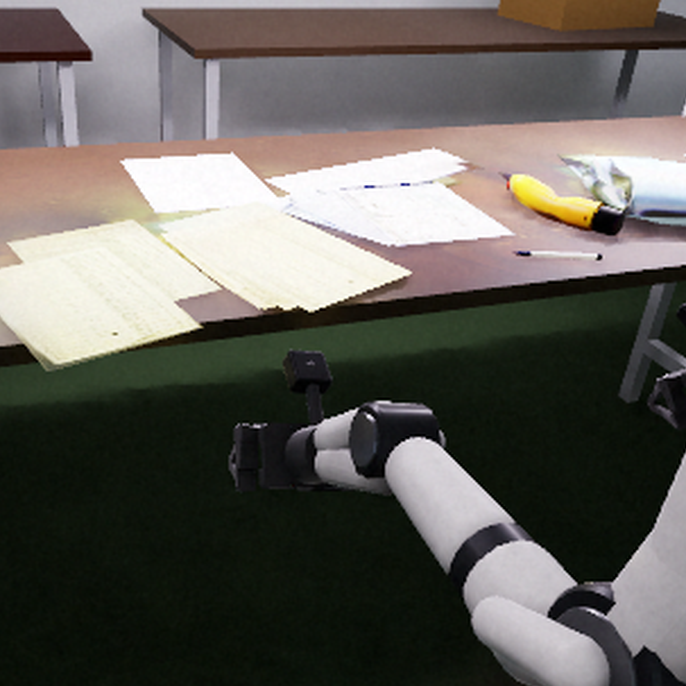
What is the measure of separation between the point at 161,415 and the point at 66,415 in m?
0.256

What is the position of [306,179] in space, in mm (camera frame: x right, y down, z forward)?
(-69, -291, 1509)

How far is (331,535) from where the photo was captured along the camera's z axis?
191.5 centimetres

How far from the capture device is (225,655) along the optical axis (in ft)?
5.220

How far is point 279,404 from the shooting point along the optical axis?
236.2cm

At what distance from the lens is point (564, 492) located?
7.021ft

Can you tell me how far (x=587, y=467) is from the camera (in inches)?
88.24

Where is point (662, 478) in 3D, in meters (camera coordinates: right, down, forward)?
(0.817, 0.354, 2.230)

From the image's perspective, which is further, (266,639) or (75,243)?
(266,639)

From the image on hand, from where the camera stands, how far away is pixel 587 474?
7.269ft

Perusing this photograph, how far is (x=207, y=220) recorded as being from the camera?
4.267 ft

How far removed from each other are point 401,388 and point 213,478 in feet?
2.279

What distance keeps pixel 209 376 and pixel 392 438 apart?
181.9 centimetres

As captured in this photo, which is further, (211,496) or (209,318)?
(211,496)

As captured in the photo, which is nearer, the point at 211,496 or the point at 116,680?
the point at 116,680

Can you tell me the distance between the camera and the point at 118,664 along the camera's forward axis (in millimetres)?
1545

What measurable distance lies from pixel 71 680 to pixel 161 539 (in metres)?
0.398
